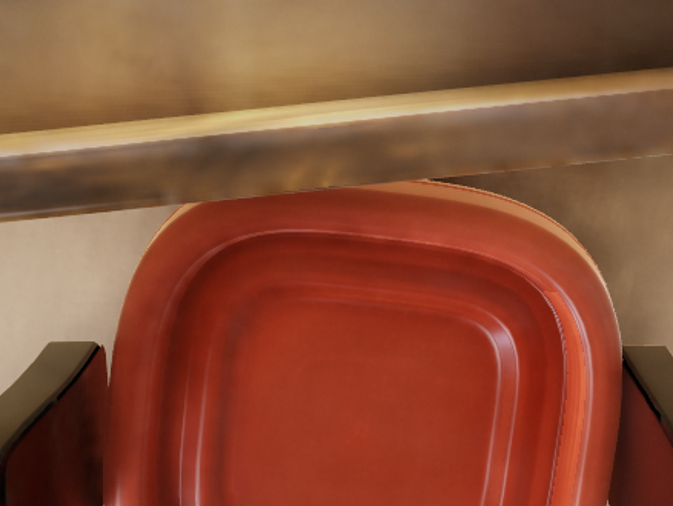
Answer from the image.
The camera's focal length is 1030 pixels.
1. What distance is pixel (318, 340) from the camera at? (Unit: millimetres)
137 millimetres
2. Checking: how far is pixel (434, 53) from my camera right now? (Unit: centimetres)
14.7 centimetres
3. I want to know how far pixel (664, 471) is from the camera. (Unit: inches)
4.4 inches
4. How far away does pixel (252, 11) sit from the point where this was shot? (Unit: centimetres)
14.6 centimetres
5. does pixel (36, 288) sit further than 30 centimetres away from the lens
no
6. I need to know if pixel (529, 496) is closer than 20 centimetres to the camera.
yes
